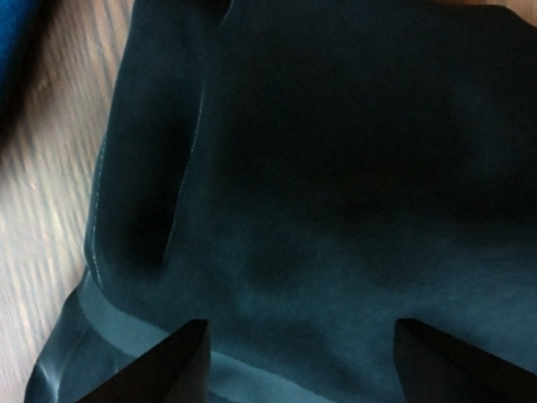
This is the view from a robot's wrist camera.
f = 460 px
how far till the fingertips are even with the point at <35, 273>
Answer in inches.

2.9 in.

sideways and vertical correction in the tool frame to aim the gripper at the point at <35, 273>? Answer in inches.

3.8 in to the left; 0.5 in down.

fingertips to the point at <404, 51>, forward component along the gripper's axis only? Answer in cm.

2.2 cm.

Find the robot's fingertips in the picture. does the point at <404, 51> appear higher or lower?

Higher.

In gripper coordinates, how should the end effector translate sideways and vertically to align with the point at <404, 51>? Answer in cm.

2.5 cm to the right; 6.5 cm up.

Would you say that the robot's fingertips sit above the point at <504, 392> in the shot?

Yes.

